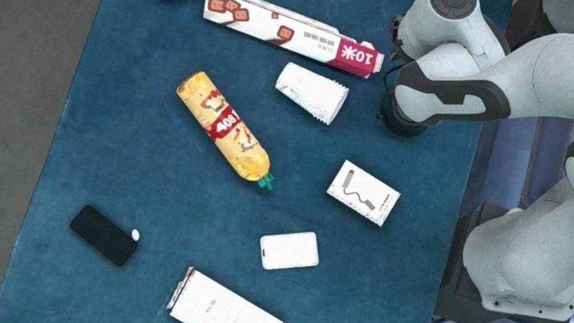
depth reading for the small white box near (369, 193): 7.0 feet.
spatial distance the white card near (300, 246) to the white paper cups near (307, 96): 0.8 feet.
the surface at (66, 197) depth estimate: 6.9 feet.
